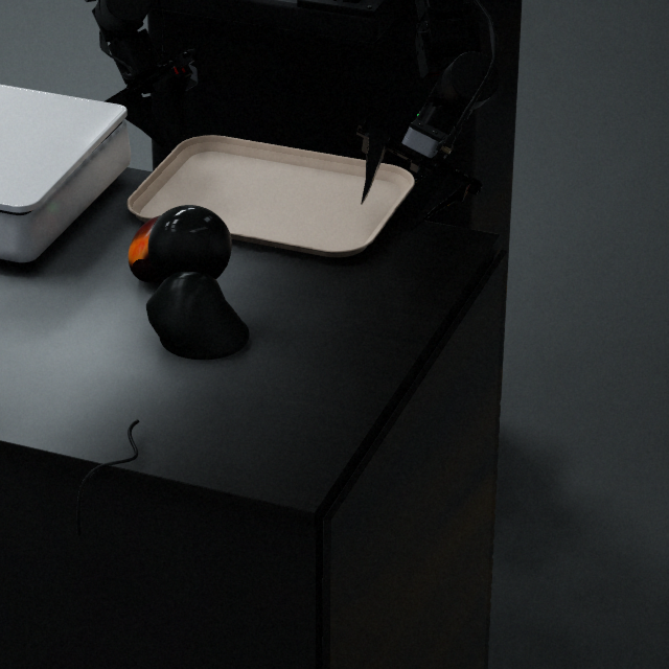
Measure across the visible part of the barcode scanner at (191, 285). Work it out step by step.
Actual span ~ 18.1 cm
Opposite edges: (176, 207), (205, 359)
Apparent span = sqrt((205 - 176)**2 + (359 - 207)**2) = 155 px
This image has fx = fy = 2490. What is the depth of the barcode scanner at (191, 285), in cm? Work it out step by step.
Depth = focal length * actual span / apparent span = 2490 * 18.1 / 155 = 290.8 cm
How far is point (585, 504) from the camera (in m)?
4.202
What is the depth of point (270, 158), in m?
3.336
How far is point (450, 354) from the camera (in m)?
2.990
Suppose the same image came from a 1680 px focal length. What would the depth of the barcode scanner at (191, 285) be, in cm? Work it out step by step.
Depth = focal length * actual span / apparent span = 1680 * 18.1 / 155 = 196.2 cm
